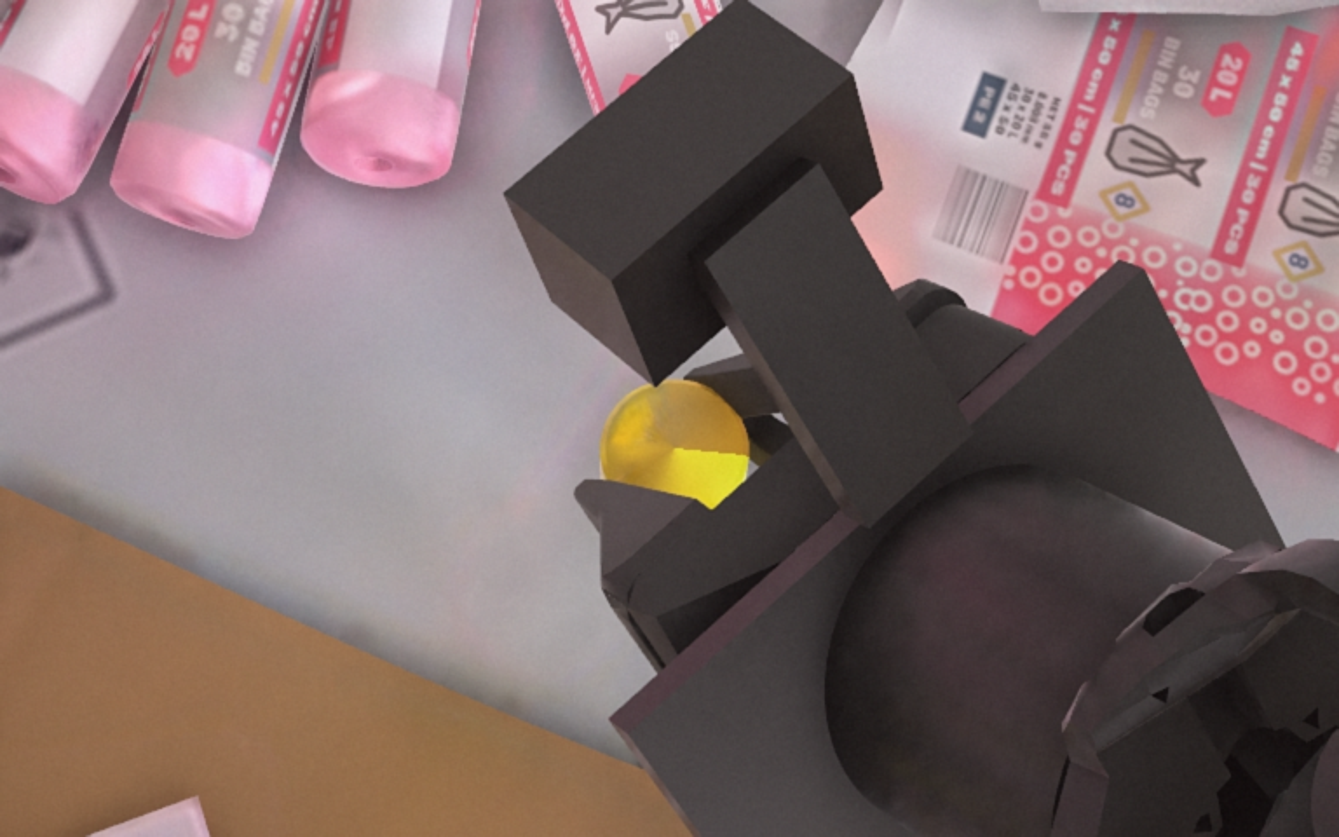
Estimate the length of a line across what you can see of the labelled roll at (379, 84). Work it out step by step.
True size ≈ 2.9 cm
Endpoints: (310, 72), (463, 99)
Size in the image = √((463 - 310)² + (99 - 72)²) = 155 px
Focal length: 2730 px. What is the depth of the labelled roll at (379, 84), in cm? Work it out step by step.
Distance = focal length × true size / size in the image = 2730 × 2.9 / 155 = 51.1 cm
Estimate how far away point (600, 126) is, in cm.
35.3
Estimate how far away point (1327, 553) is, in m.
0.318
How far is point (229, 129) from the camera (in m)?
0.507
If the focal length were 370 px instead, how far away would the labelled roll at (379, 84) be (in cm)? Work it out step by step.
Distance = focal length × true size / size in the image = 370 × 2.9 / 155 = 6.9 cm
